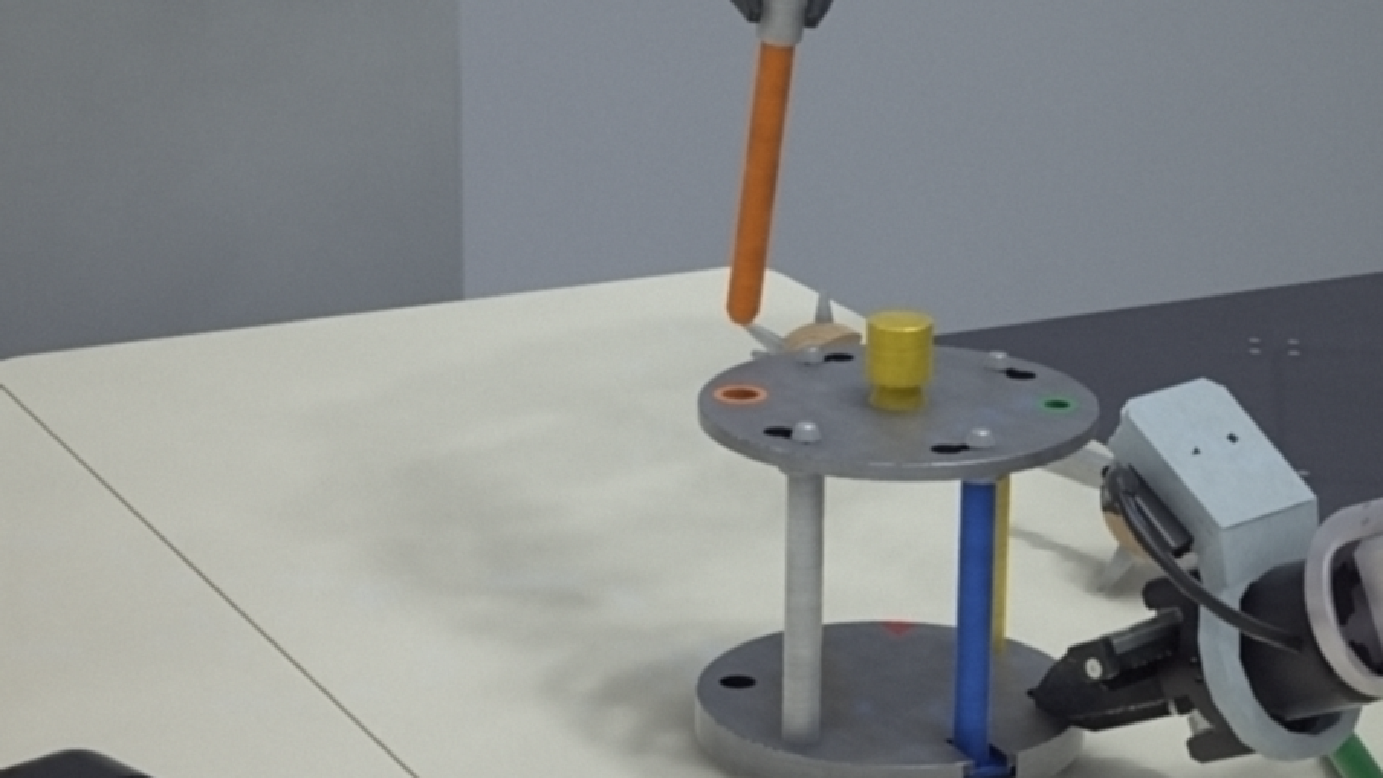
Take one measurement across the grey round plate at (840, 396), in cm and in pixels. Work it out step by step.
Physical size: about 13.3 cm
Edge pixels: (698, 396), (1093, 396)
Apparent size = 1093 - 698 = 395 px
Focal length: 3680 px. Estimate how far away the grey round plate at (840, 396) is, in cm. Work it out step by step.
Depth = focal length * physical size / apparent size = 3680 * 13.3 / 395 = 123.9 cm
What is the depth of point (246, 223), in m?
1.786
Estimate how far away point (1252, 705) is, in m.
1.147
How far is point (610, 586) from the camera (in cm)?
140.0
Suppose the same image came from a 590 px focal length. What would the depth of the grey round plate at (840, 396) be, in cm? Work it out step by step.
Depth = focal length * physical size / apparent size = 590 * 13.3 / 395 = 19.9 cm
